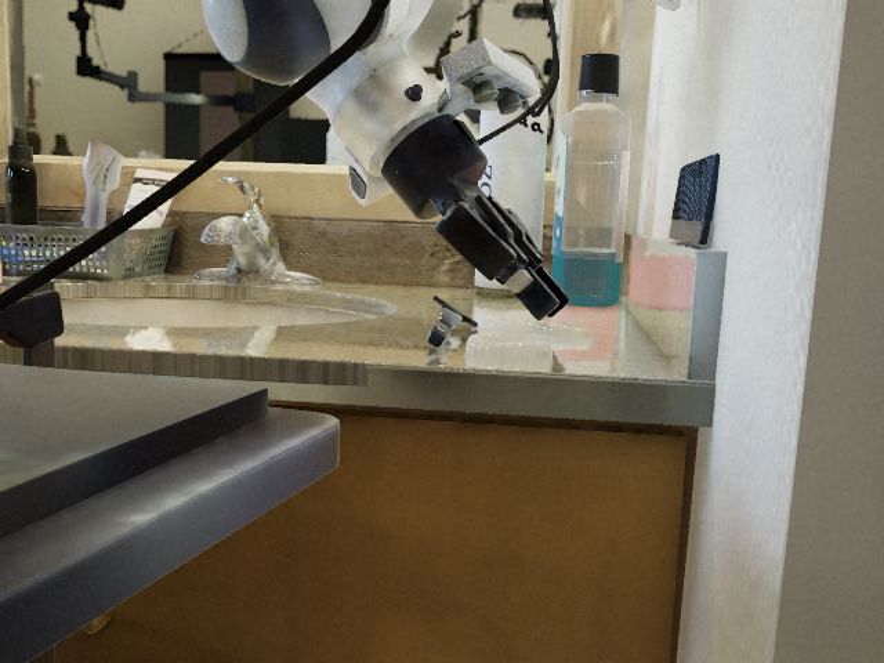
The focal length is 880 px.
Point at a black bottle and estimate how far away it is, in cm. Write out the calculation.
Location: (21, 195)
Endpoints: (4, 193), (38, 193)
Apparent size = 38 - 4 = 34 px
Actual size: about 4.2 cm
Depth = focal length * actual size / apparent size = 880 * 4.2 / 34 = 108.7 cm
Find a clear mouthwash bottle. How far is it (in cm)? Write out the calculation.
Location: (576, 214)
Endpoints: (585, 306), (596, 92)
Apparent size = sqrt((596 - 585)^2 + (306 - 92)^2) = 214 px
Actual size: about 22.8 cm
Depth = focal length * actual size / apparent size = 880 * 22.8 / 214 = 93.8 cm
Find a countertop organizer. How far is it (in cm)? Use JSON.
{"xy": [116, 275], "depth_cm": 99.5}
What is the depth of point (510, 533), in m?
0.581
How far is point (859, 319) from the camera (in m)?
0.347
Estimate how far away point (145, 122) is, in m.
1.128
